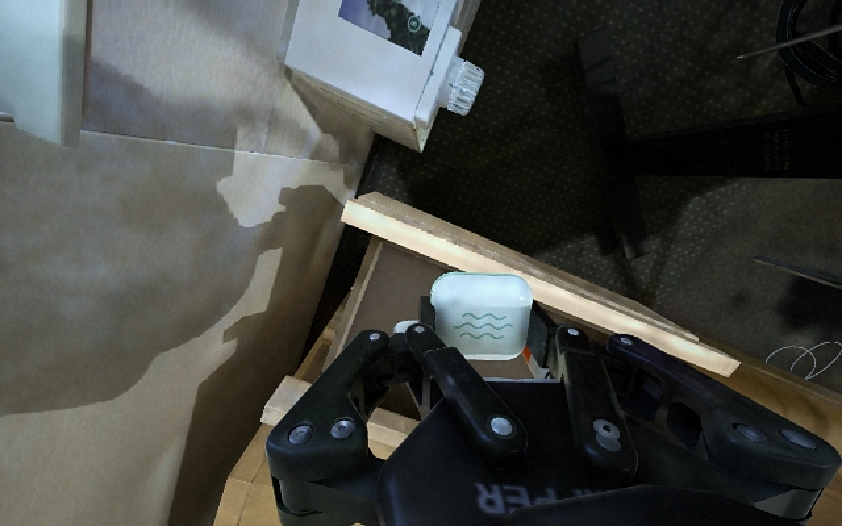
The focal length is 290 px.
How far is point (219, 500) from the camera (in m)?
0.629
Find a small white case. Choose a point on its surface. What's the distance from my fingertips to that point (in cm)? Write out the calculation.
Where the fingertips would meet: pixel (475, 309), depth ~ 17.0 cm
Small white case: pixel (497, 316), depth ~ 14.4 cm
Ahead = object depth - fingertip depth = 14.4 - 17.0 = -2.6 cm
Right of the fingertips ~ 0.7 cm
Down from the fingertips ~ 0.0 cm
Distance = sqrt(ahead**2 + right**2 + down**2) = sqrt((-2.6)**2 + 0.7**2 + 0.0**2) = 2.7 cm
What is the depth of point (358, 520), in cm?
6.7
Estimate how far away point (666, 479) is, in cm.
6.3
